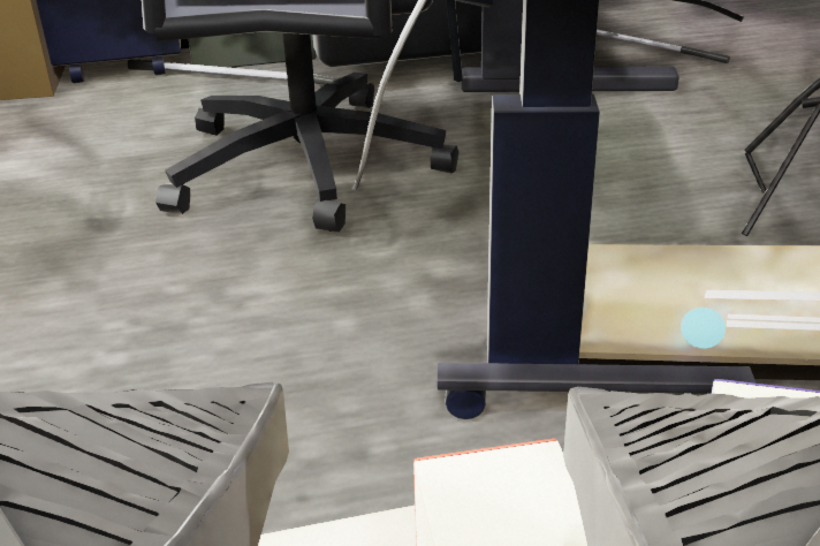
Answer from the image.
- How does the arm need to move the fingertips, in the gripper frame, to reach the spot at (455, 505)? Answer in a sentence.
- Measured from the fingertips in the gripper frame, the spot at (455, 505) lies 5 mm right, 39 mm down and 22 mm forward.
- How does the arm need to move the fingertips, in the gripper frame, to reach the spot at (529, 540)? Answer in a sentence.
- Measured from the fingertips in the gripper frame, the spot at (529, 540) lies 18 mm right, 40 mm down and 13 mm forward.
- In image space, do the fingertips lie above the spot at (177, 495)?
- Yes.
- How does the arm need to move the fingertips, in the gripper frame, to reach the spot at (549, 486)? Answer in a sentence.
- Measured from the fingertips in the gripper frame, the spot at (549, 486) lies 23 mm right, 37 mm down and 26 mm forward.
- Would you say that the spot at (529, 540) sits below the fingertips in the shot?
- Yes.
